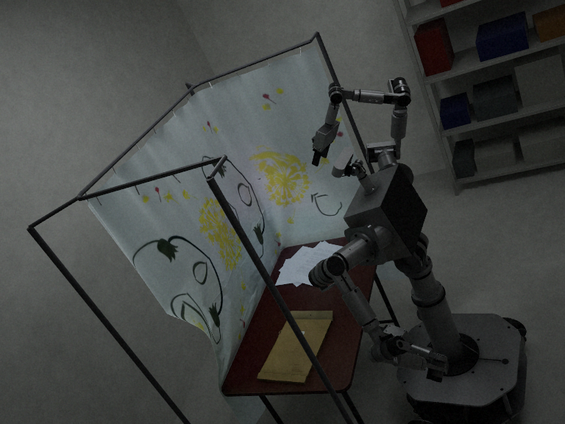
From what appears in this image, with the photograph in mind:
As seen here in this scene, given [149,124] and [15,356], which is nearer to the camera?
[15,356]

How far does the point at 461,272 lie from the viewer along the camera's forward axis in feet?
10.723

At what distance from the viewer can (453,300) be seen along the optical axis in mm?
3103

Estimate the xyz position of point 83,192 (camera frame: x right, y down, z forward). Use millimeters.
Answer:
(-683, -67, 1776)

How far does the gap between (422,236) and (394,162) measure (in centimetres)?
35.1

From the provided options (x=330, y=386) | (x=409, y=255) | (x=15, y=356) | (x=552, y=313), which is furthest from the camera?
(x=552, y=313)

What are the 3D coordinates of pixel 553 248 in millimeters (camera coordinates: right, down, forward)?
(1627, 219, 3107)

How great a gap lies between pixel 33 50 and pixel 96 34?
0.541m

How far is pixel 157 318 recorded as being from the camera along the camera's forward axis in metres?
3.298

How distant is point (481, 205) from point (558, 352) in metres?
1.419

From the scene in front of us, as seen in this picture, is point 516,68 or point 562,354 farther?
point 516,68

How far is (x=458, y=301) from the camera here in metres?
3.080

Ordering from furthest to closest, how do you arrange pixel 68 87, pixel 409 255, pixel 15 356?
1. pixel 68 87
2. pixel 15 356
3. pixel 409 255

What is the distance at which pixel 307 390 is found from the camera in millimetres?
2014

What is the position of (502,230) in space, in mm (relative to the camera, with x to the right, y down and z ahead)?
(1458, 120, 3436)

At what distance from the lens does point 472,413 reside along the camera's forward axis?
90.36 inches

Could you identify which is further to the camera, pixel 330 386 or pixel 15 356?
pixel 15 356

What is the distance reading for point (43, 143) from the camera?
2.800 m

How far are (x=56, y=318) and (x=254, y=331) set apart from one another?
1.056m

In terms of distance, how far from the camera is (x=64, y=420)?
8.507 feet

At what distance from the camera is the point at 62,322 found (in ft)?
8.833

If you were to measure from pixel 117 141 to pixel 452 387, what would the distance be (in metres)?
2.396

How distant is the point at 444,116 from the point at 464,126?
0.157m
